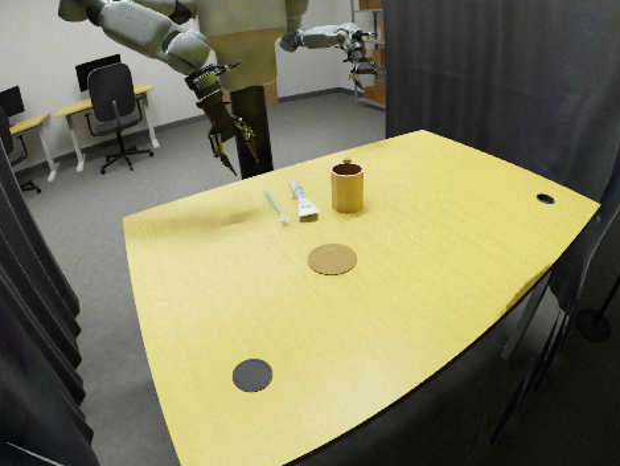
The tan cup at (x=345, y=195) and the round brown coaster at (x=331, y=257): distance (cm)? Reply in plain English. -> The tan cup at (x=345, y=195) and the round brown coaster at (x=331, y=257) are 18.3 cm apart.
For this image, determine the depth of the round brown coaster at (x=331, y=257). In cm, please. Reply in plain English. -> From where the picture was taken, the round brown coaster at (x=331, y=257) is about 70.1 cm away.
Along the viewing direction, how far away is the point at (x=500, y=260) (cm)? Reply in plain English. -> From the viewpoint of this photo, the point at (x=500, y=260) is 65.0 cm away.
